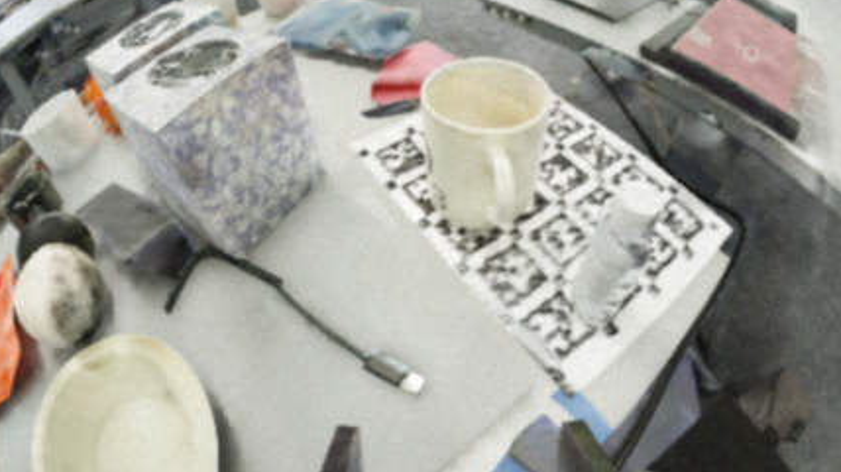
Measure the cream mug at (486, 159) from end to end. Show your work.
True size ≈ 12.4 cm
Endpoints: (486, 57), (486, 228)
Apparent size = 228 - 57 = 171 px
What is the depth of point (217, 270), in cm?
28.7
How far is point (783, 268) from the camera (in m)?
1.052
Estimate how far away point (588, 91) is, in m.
1.673
